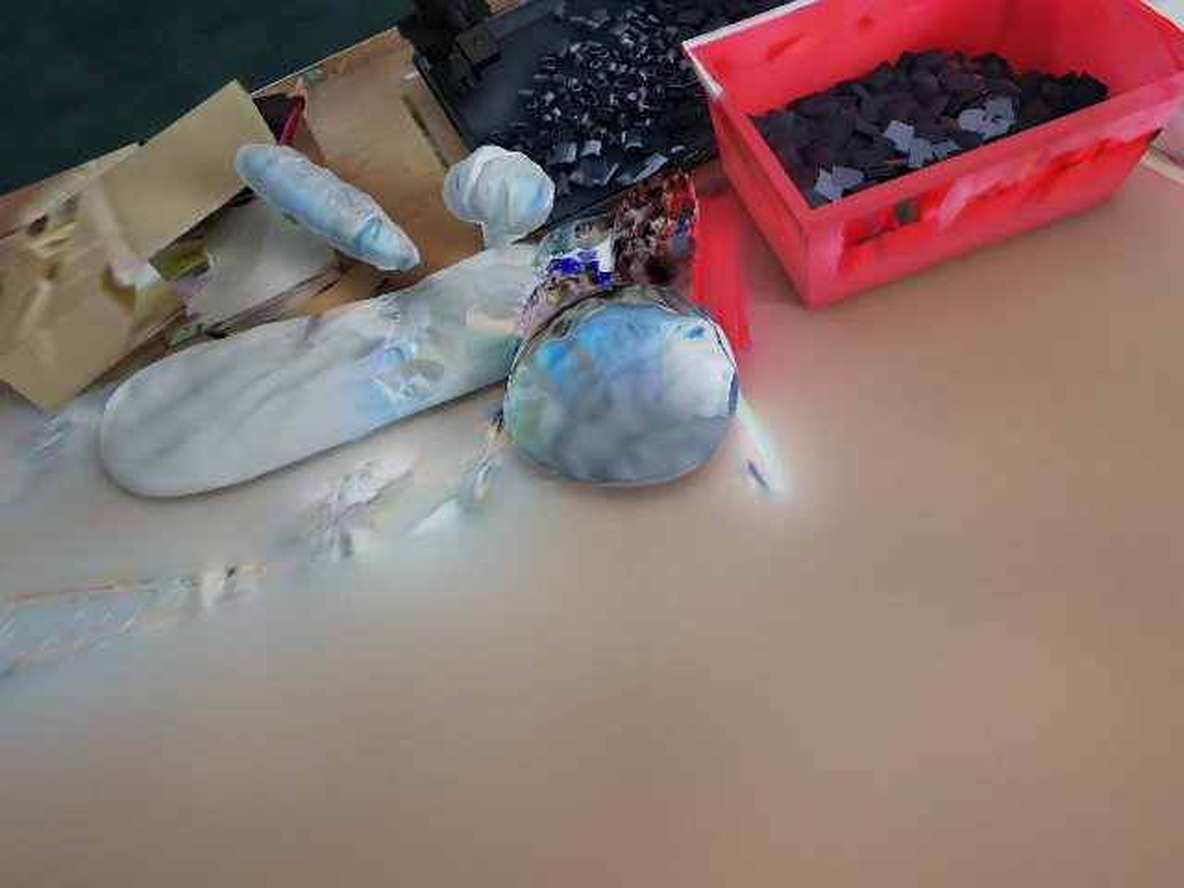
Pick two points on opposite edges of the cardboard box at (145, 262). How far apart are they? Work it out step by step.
Actual size: about 19.1 cm
Opposite edges: (87, 185), (182, 312)
Size in the image = sqrt((182 - 87)^2 + (312 - 185)^2) = 159 px
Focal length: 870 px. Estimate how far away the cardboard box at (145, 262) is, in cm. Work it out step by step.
Depth = focal length * actual size / size in the image = 870 * 19.1 / 159 = 104.5 cm
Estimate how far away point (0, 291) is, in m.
0.96
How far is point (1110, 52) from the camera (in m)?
0.82
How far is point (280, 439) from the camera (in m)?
0.87
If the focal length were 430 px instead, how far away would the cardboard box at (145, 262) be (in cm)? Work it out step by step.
Depth = focal length * actual size / size in the image = 430 * 19.1 / 159 = 51.7 cm
